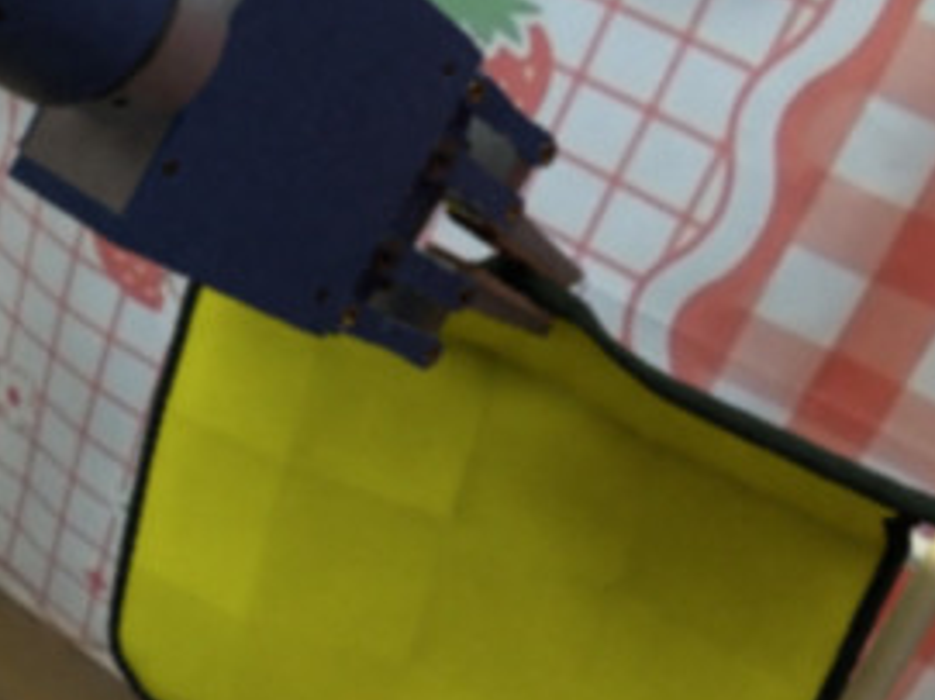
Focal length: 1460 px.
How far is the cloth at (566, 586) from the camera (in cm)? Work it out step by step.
Real size ≈ 28.2 cm
Edge pixels: (148, 413), (838, 699)
Size in pixels = √((838 − 148)² + (699 − 413)²) = 747 px
Distance from the camera = focal length × real size / size in pixels = 1460 × 28.2 / 747 = 55.1 cm
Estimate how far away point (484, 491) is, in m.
0.554
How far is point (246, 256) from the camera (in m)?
0.327
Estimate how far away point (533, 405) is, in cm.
53.0
